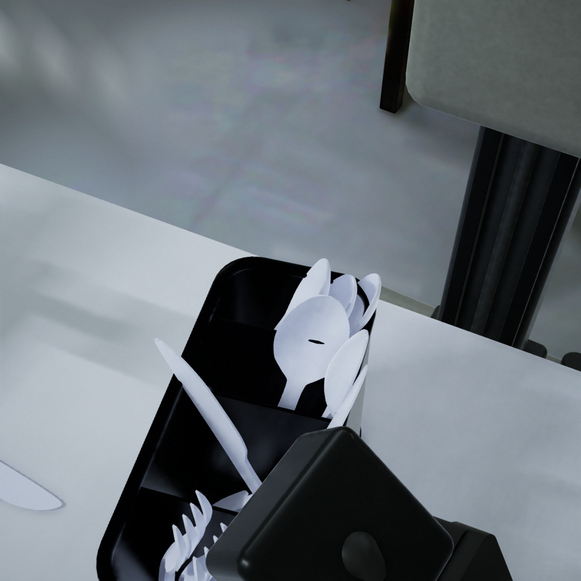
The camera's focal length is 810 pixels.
Could you check which is nearer to the camera, the white knife at (22, 487) or the white spoon at (337, 392)?
white spoon
Could you check which is nearer to the camera, point (301, 580) or the white fork at (191, 540)?
point (301, 580)
Could you check which is nearer to the camera, point (565, 17) or point (482, 157)?
point (565, 17)
Could you check which is nearer to the camera, point (474, 172) or point (494, 5)?
point (494, 5)
What's the camera depth reading for point (491, 55), in m? Leave out the unit.
0.52
